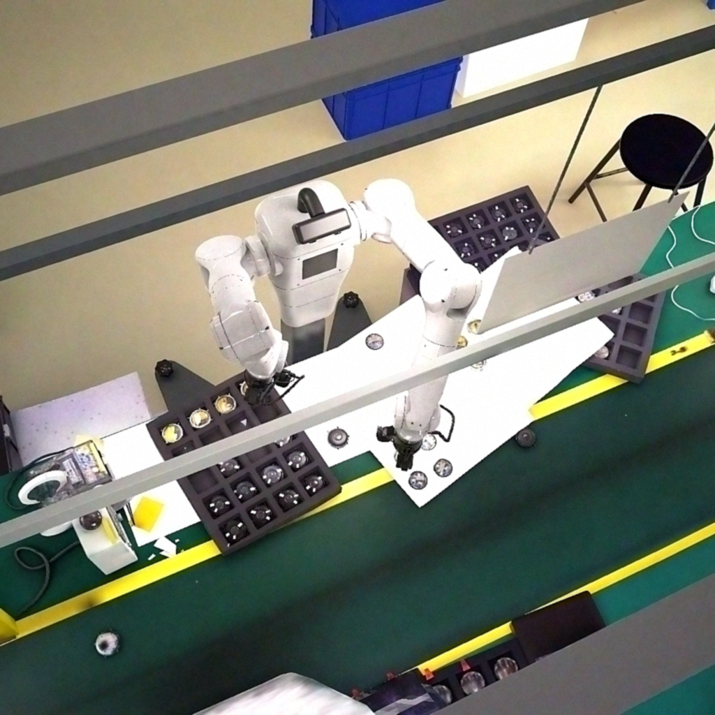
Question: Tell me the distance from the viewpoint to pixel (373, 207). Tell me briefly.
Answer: Looks like 6.9 feet.

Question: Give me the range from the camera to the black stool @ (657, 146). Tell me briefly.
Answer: I'd estimate 11.1 feet.

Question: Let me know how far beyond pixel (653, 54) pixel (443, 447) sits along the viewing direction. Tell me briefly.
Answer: Roughly 3.4 feet.

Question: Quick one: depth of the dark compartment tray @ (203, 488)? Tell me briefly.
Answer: Approximately 7.5 feet.

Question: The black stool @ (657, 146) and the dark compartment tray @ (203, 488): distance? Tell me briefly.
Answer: roughly 7.1 feet

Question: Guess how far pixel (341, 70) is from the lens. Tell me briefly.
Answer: Roughly 4.3 feet from the viewpoint.

